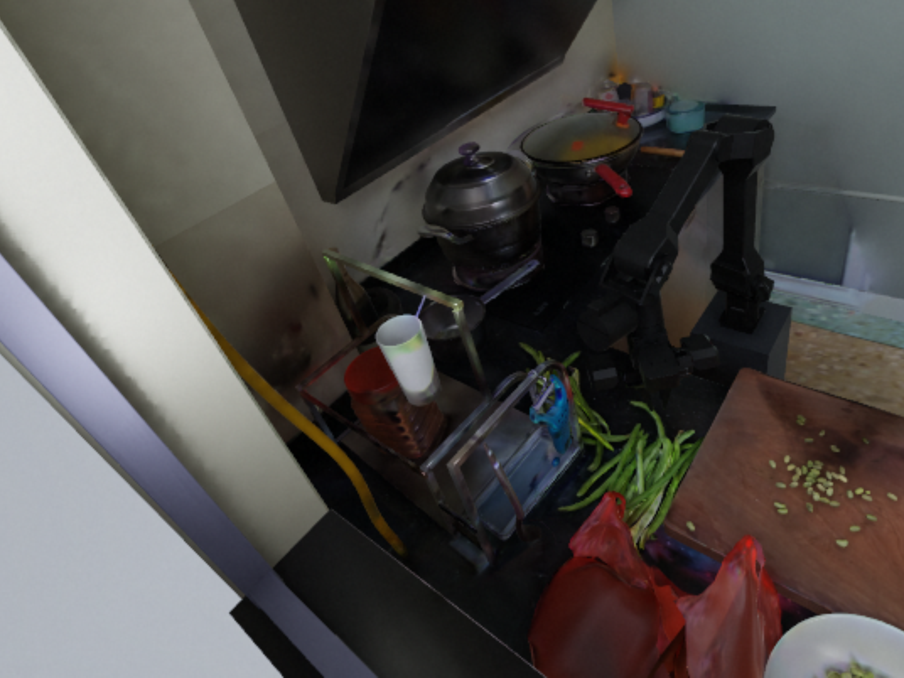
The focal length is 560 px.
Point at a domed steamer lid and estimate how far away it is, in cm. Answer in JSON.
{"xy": [478, 177], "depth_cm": 115.3}
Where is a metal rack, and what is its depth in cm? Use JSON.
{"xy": [462, 430], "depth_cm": 74.6}
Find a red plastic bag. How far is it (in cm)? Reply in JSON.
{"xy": [599, 606], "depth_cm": 61.4}
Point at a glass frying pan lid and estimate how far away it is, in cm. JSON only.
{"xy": [586, 144], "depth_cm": 139.4}
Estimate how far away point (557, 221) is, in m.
1.457
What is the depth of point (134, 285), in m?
0.424
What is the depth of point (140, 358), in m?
0.439
